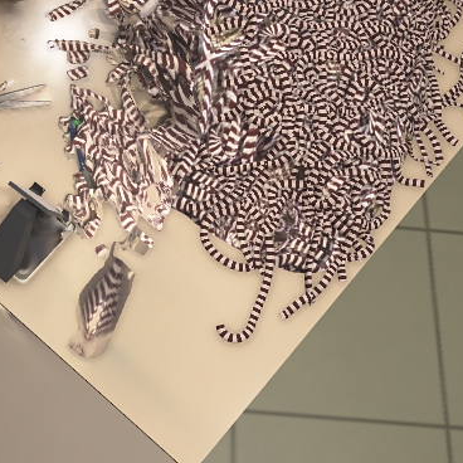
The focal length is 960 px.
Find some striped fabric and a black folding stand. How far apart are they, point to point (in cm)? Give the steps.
Striped fabric: pixel (94, 331), depth ≈ 124.7 cm
Black folding stand: pixel (24, 222), depth ≈ 122.5 cm
Difference in the image plane ≈ 16.8 cm
Depth difference = 124.7 - 122.5 = 2.2 cm
Distance = sqrt(difference in the image plane^2 + depth difference^2) = sqrt(16.8^2 + 2.2^2) = 16.9 cm
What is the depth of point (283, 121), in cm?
134.4
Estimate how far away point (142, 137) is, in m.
1.34
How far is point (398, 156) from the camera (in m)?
1.37
